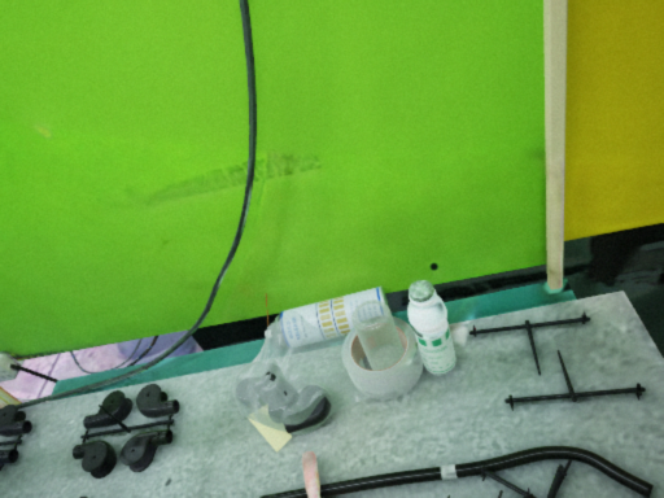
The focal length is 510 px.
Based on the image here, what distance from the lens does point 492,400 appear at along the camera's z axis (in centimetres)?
65.1

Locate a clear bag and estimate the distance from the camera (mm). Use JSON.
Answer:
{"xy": [296, 349], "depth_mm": 742}

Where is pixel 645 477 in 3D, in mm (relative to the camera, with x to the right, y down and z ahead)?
(331, 242, 542)

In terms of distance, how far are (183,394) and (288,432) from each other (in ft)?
0.69

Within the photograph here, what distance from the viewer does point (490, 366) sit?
68.5 cm

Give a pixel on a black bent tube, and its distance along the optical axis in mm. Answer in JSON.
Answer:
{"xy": [326, 488], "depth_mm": 617}

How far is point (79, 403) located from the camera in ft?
2.79

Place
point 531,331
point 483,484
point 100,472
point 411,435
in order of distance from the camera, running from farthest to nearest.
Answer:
point 100,472 > point 531,331 > point 411,435 > point 483,484

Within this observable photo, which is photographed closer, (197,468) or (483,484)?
(483,484)

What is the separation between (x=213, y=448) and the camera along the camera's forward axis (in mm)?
718

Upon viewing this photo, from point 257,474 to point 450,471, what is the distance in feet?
0.82

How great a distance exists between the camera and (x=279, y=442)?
69.1cm

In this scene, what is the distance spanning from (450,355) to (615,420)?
0.650 ft

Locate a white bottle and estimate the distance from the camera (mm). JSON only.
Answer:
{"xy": [438, 362], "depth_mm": 671}

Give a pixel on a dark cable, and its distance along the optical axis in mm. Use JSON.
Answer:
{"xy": [252, 130], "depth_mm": 568}

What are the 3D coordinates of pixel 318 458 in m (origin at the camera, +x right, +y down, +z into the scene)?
(-0.018, 0.271, 0.663)

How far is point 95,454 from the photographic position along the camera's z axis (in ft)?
2.42

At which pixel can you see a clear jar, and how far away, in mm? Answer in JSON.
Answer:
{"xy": [384, 331], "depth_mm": 654}

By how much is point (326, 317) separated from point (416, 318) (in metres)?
0.20

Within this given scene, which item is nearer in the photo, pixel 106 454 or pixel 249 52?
pixel 249 52

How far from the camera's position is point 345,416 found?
69.4 centimetres

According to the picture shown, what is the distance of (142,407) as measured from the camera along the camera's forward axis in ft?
2.53
